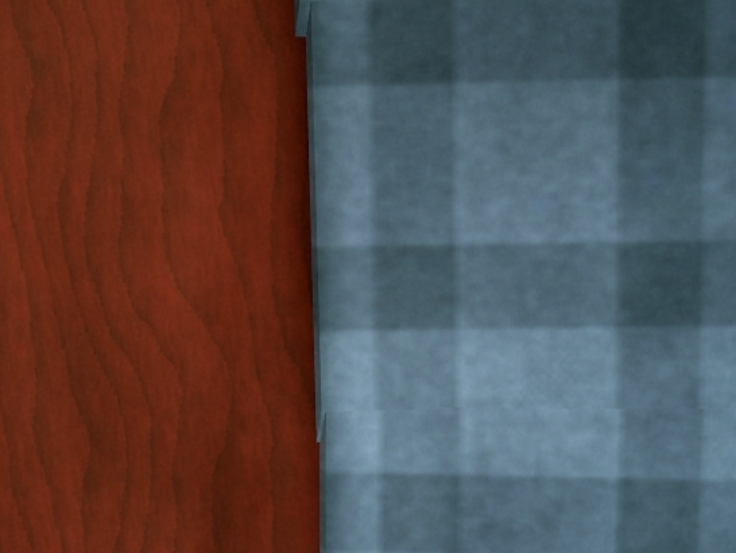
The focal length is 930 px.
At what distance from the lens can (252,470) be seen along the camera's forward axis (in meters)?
0.163

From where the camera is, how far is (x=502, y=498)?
157mm

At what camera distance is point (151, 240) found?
0.521 feet

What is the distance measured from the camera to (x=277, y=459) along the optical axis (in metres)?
0.162

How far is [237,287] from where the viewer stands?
0.159 meters

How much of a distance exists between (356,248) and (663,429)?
59mm

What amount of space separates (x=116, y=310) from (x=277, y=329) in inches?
1.10

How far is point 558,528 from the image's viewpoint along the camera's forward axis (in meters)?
0.157

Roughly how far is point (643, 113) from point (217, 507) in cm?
9.9

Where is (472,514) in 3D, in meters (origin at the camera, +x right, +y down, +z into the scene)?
(0.018, 0.040, 0.157)

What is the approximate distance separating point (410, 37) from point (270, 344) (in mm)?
57

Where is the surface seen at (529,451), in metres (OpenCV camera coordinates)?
(0.027, 0.029, 0.155)

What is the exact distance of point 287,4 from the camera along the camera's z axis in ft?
0.502

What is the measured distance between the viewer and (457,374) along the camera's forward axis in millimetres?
154

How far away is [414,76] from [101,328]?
69mm

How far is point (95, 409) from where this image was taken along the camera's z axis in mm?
163

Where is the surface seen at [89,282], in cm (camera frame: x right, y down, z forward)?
(-4.8, 0.1, 16.0)

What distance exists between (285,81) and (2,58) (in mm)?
48
